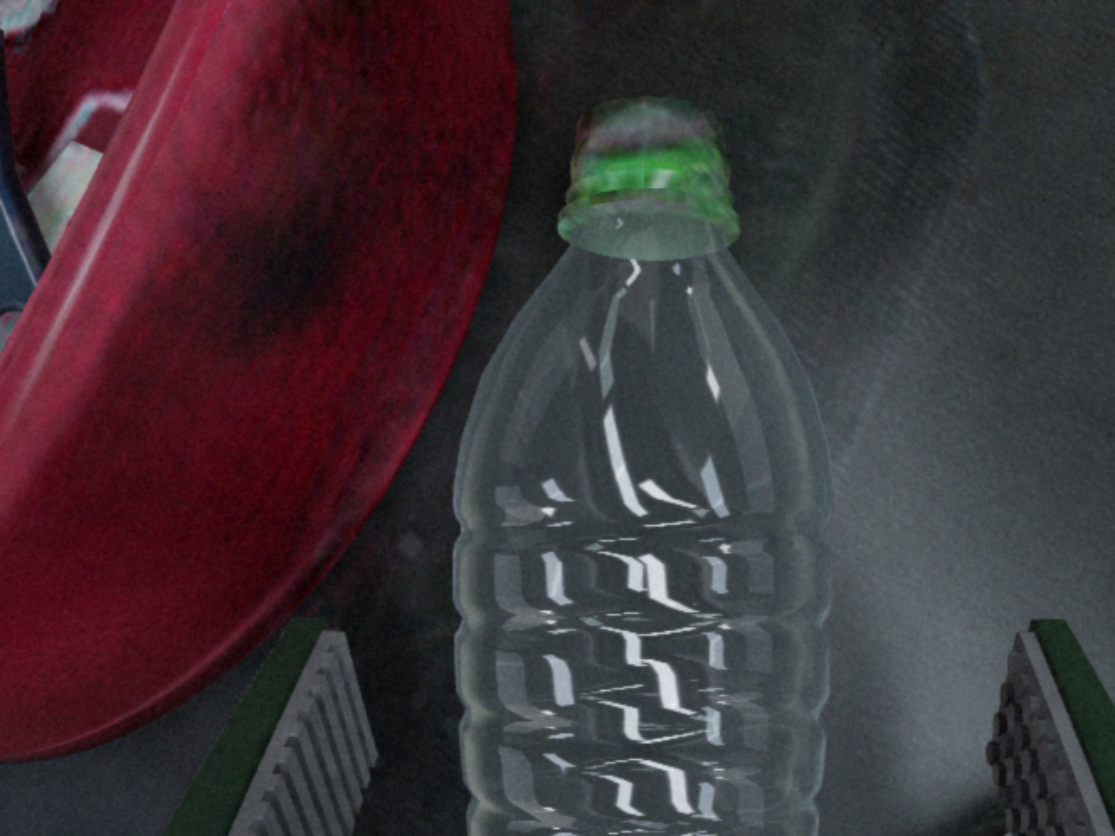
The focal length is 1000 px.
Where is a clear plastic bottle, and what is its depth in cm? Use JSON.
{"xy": [686, 518], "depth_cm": 13.5}
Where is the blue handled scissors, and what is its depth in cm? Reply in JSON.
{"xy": [7, 258], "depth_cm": 14.4}
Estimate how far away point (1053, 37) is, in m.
0.195
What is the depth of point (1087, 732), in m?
0.103
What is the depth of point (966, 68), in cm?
19.5
